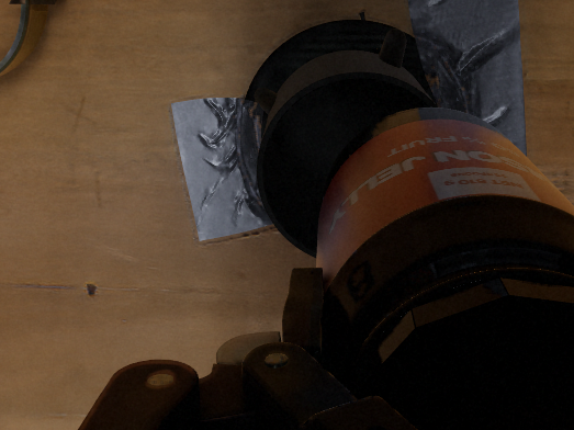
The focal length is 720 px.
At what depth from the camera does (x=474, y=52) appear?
0.325m

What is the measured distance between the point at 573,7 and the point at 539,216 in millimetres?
219

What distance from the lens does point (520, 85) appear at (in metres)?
0.329

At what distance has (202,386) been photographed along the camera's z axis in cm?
12.2

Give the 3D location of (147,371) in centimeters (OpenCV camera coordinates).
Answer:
(-2.3, 2.5, 11.8)

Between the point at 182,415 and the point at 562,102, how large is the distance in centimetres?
27.8

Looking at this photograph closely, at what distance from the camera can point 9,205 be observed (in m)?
0.362

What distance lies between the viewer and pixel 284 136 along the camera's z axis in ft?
1.114

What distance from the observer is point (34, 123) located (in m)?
0.348

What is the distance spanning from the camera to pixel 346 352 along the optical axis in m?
0.136

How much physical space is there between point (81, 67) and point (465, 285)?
264mm

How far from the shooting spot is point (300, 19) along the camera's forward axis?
32.5 cm

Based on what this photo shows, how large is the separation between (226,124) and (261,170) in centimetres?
7.1

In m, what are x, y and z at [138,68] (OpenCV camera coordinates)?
(-0.069, -0.068, 0.336)

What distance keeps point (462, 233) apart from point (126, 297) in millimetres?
273

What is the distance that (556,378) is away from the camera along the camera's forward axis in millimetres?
125

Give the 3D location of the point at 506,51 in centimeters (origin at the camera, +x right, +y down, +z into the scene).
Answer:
(10.1, -7.6, 32.5)
